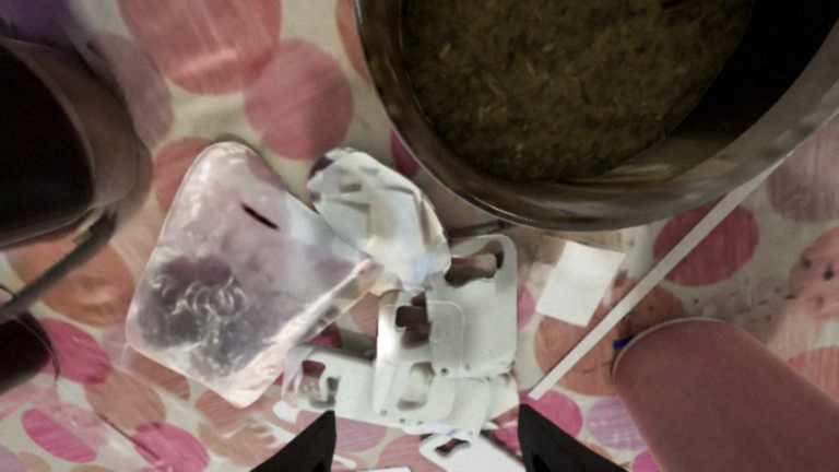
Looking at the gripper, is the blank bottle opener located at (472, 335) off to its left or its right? Pretty sure it's right.
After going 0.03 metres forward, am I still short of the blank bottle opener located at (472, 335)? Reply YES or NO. YES
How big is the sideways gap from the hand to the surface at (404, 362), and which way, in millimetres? Should be 11 millimetres to the left.
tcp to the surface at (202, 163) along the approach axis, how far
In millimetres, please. Roughly 53 millimetres ahead of the tips.
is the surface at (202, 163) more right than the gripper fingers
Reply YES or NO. NO
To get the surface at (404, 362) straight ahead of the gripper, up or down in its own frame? Move the gripper down.
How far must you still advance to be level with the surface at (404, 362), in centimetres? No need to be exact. The surface at (404, 362) is 6 centimetres ahead.
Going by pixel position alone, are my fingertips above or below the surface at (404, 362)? In the photo, the fingertips are below the surface at (404, 362).
